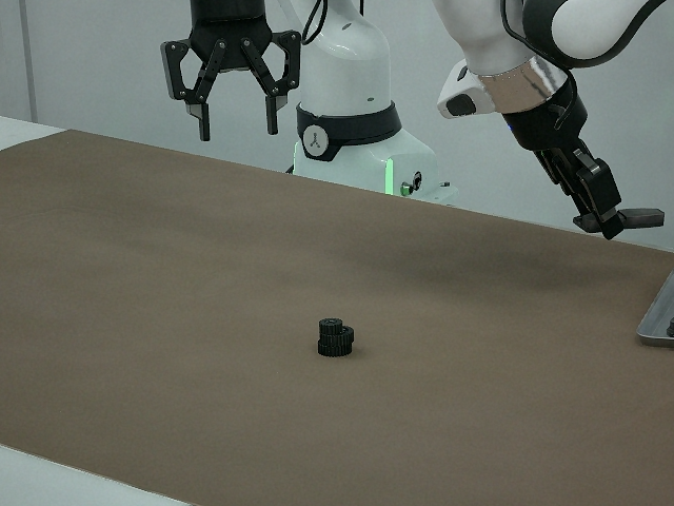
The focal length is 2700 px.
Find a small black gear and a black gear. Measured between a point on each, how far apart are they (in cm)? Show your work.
Small black gear: at (336, 325), depth ≈ 254.3 cm
Black gear: at (332, 342), depth ≈ 254.5 cm
Offset across the image ≈ 1.6 cm
Depth offset = 254.5 - 254.3 = 0.2 cm
Distance = sqrt(offset across the image^2 + depth offset^2) = sqrt(1.6^2 + 0.2^2) = 1.6 cm
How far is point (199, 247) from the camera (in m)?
2.90
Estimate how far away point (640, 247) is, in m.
2.85
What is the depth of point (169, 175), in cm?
317.6
